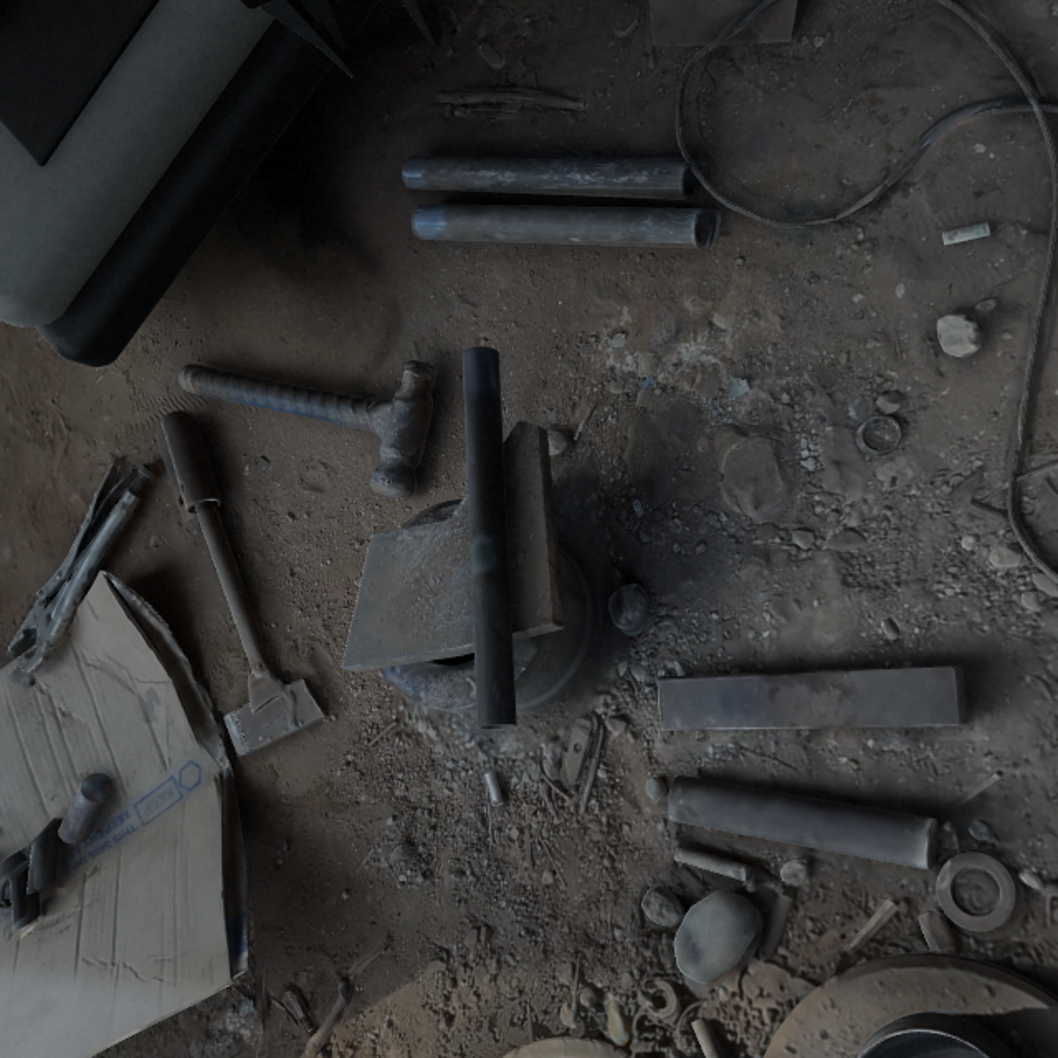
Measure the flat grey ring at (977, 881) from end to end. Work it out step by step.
Actual span ≈ 5.2 cm
Edges: (936, 890), (1018, 890)
Span in pixels = 1018 - 936 = 82 px
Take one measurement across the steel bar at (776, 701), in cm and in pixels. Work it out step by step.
Actual span ≈ 21.9 cm
Edges: (659, 706), (965, 694)
Span in pixels = sqrt((965 - 659)^2 + (706 - 694)^2) = 306 px
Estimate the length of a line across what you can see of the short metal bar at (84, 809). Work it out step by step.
Actual span ≈ 6.8 cm
Edges: (69, 842), (103, 773)
Span in pixels = sqrt((103 - 69)^2 + (842 - 773)^2) = 77 px
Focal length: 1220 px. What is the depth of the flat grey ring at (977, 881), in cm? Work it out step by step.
Depth = focal length * actual span / span in pixels = 1220 * 5.2 / 82 = 77.4 cm
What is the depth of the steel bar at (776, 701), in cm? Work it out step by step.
Depth = focal length * actual span / span in pixels = 1220 * 21.9 / 306 = 87.3 cm
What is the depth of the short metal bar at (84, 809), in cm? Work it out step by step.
Depth = focal length * actual span / span in pixels = 1220 * 6.8 / 77 = 107.7 cm
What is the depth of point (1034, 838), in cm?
80.8
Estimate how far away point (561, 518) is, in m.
1.000
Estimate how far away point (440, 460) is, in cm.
105.6
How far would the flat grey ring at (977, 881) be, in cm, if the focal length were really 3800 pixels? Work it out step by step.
Depth = focal length * actual span / span in pixels = 3800 * 5.2 / 82 = 241.0 cm
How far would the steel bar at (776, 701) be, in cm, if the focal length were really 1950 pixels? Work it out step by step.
Depth = focal length * actual span / span in pixels = 1950 * 21.9 / 306 = 139.6 cm
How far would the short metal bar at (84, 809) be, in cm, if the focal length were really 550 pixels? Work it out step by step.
Depth = focal length * actual span / span in pixels = 550 * 6.8 / 77 = 48.6 cm
